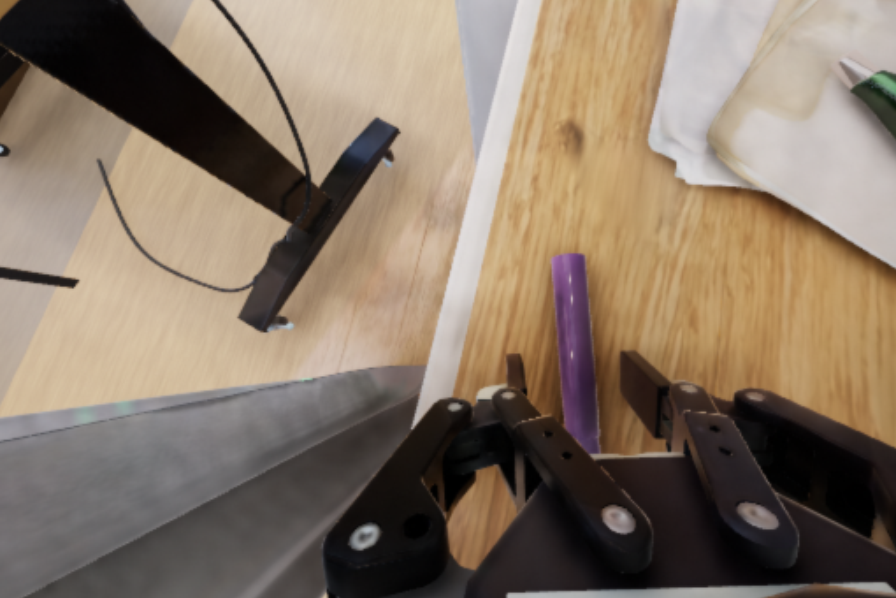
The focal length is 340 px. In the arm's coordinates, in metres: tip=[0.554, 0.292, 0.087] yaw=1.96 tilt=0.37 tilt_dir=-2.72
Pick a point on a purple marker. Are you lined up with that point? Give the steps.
Purple marker: pixel (573, 315)
Spot straight below the gripper: (566, 369)
Offset right in the image ≈ 0.005 m
Offset up in the image ≈ 0.026 m
Image right, in the arm's axes = (cos(yaw), sin(yaw)) = (cos(1.96), sin(1.96)) = (-0.379, 0.925)
Image up, in the arm's axes = (-sin(yaw), cos(yaw)) = (-0.925, -0.379)
Move = offset right × image right + offset up × image up = 0.005 × (-0.379, 0.925) + 0.026 × (-0.925, -0.379) = (-0.026, -0.005) m
Goal = tip + move = (0.554, 0.292) + (-0.026, -0.005) = (0.528, 0.287) m
Distance to move = √((-0.026)² + (-0.005)²) = 0.026 m
Lined up (within 0.02 m)? 0.026 ≥ 0.02, so no
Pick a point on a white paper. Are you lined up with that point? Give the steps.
White paper: pixel (708, 32)
Spot straight below the gripper: (566, 369)
Offset right in the image ≈ 0.107 m
Offset up in the image ≈ 0.201 m
Image right, in the arm's axes = (cos(yaw), sin(yaw)) = (cos(1.96), sin(1.96)) = (-0.379, 0.925)
Image up, in the arm's axes = (-sin(yaw), cos(yaw)) = (-0.925, -0.379)
Move = offset right × image right + offset up × image up = 0.107 × (-0.379, 0.925) + 0.201 × (-0.925, -0.379) = (-0.226, 0.023) m
Goal = tip + move = (0.554, 0.292) + (-0.226, 0.023) = (0.328, 0.315) m
Distance to move = √((-0.226)² + 0.023²) = 0.227 m
Lined up (within 0.02 m)? 0.227 ≥ 0.02, so no
